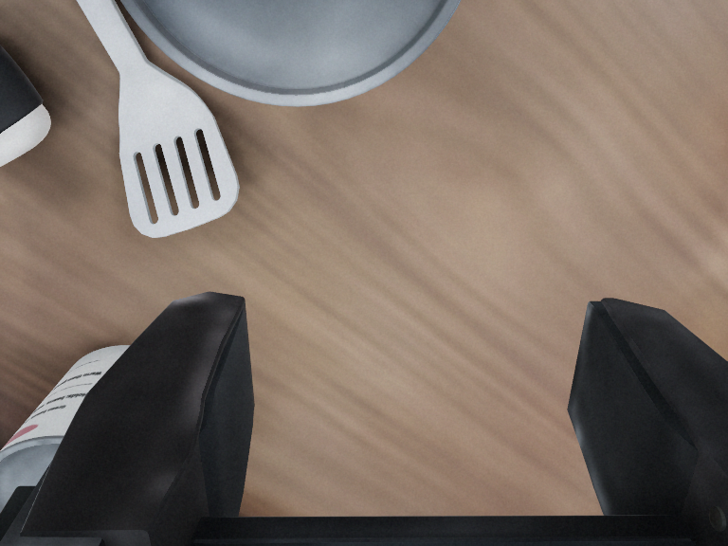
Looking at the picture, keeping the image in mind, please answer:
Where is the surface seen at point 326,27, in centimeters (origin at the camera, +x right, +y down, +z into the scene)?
(-0.7, -4.3, 11.5)

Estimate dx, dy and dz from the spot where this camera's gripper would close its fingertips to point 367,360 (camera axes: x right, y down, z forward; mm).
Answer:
(-7, 19, 134)

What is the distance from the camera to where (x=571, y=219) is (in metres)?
0.211

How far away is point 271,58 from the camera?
0.118 metres

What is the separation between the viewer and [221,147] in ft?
0.623

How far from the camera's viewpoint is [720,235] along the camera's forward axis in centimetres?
21.3

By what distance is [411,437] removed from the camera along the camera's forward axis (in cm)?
26.3

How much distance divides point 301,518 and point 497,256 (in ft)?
0.515

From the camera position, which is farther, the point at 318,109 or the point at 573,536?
the point at 318,109

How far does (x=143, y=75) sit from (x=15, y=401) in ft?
0.486

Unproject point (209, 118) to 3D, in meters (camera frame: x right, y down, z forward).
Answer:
(-0.044, -0.045, 0.190)

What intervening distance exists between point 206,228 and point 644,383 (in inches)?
6.38

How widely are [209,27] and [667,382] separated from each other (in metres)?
0.092

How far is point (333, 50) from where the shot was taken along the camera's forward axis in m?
0.117

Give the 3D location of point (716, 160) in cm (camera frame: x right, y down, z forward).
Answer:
(10.7, -3.4, 20.0)

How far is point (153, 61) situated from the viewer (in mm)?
189

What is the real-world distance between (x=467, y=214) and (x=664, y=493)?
0.463 feet

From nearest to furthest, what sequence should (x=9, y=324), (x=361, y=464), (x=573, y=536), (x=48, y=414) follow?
1. (x=573, y=536)
2. (x=48, y=414)
3. (x=9, y=324)
4. (x=361, y=464)

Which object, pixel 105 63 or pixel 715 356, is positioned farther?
pixel 105 63

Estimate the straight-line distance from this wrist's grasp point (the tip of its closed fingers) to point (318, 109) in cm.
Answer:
10.7

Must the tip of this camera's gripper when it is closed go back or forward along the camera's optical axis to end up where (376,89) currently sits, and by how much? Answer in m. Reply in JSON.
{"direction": "forward", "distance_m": 0.082}

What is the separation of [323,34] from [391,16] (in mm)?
12

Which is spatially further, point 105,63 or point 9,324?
point 9,324

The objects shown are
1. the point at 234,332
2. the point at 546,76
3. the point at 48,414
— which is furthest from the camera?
the point at 48,414

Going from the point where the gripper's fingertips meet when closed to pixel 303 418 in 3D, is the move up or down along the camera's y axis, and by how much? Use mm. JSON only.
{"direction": "down", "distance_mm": 44}

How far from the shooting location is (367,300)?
0.230 meters

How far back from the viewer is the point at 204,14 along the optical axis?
11.4 cm
